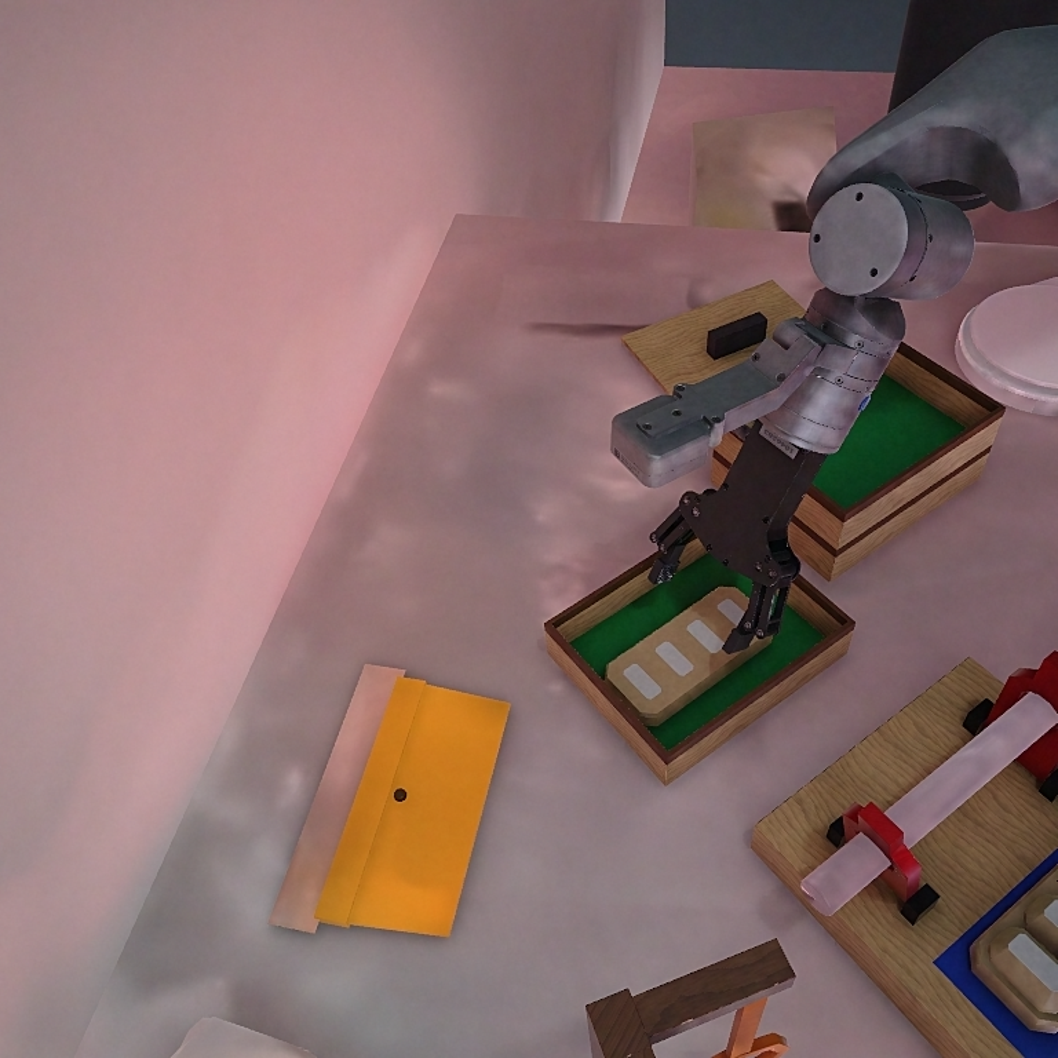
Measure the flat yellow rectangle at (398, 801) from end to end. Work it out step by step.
Real span ≈ 17.5 cm
Edge pixels: (359, 925), (435, 686)
Span in the image = √((435 − 359)² + (925 − 686)²) = 251 px
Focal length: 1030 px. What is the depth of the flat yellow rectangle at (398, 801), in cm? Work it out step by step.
Depth = focal length × real span ÷ span in the image = 1030 × 17.5 ÷ 251 = 71.8 cm
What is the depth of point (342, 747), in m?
0.735
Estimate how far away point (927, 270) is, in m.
0.560
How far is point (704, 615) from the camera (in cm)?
76.1
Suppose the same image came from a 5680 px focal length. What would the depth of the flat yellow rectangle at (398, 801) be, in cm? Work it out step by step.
Depth = focal length × real span ÷ span in the image = 5680 × 17.5 ÷ 251 = 396.0 cm
